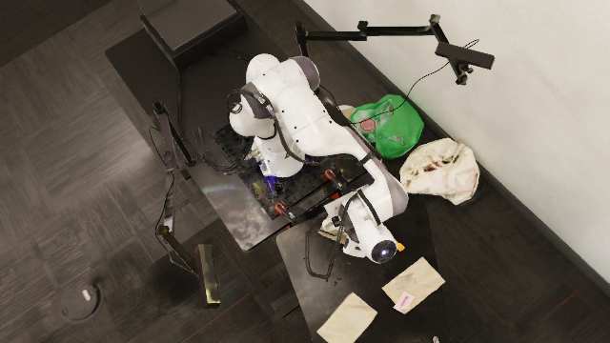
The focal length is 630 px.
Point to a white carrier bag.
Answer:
[441, 174]

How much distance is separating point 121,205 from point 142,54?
103.9 cm

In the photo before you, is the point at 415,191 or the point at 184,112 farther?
the point at 415,191

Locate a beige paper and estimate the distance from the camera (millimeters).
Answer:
[419,274], 1954 millimeters

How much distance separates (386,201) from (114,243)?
2.141 m

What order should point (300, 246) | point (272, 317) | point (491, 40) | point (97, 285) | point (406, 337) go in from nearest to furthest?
point (406, 337), point (300, 246), point (491, 40), point (272, 317), point (97, 285)

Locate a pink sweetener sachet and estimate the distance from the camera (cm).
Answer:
[404,304], 191.0 cm

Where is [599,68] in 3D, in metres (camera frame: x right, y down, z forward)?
(0.917, -0.321, 1.965)

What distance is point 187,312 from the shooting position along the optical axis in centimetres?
306.0

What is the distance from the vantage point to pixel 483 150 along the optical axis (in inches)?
117.08

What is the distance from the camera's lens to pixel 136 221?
132.32 inches

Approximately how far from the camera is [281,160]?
85.59 inches

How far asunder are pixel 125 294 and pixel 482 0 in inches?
85.00

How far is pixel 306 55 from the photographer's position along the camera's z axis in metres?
2.264

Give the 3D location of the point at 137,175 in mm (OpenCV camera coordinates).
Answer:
(-928, 24, 3507)

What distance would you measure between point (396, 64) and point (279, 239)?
1482 millimetres

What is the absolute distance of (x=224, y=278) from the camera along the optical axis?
10.236 ft

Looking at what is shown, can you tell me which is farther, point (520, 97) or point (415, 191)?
point (415, 191)

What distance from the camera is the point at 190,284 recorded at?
3133 mm

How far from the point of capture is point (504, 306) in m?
2.844
